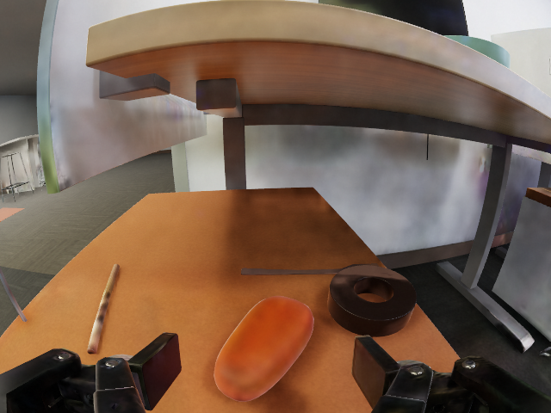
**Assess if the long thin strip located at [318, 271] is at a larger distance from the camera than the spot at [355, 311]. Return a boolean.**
true

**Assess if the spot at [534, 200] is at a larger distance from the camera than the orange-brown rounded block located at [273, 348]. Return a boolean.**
true

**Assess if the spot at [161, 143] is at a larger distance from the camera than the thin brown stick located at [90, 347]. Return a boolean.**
true

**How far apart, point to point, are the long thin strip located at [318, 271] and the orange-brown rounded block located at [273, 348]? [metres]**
0.124 metres

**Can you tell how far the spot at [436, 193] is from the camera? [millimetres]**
1070 millimetres

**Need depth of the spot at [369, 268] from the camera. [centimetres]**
21.5 centimetres

